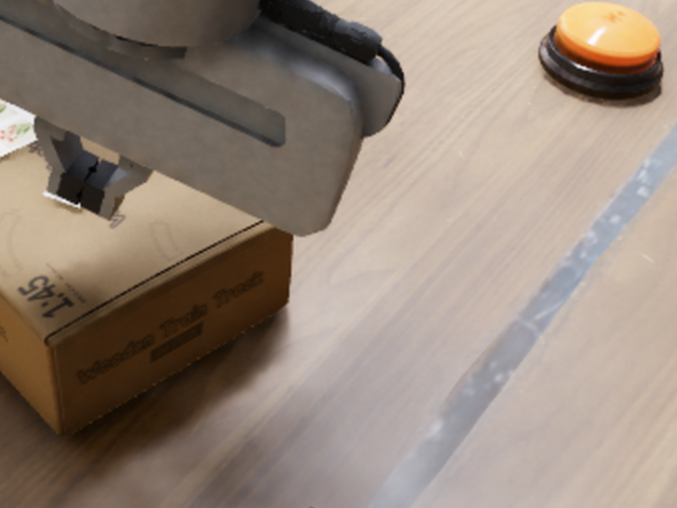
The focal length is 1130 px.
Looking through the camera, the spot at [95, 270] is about 20.0in away.
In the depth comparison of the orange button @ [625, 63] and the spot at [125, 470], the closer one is the spot at [125, 470].
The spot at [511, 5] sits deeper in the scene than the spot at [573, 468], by 12.9in.
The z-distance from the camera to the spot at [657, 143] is 29.7in.
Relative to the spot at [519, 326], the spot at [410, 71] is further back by 6.9in.
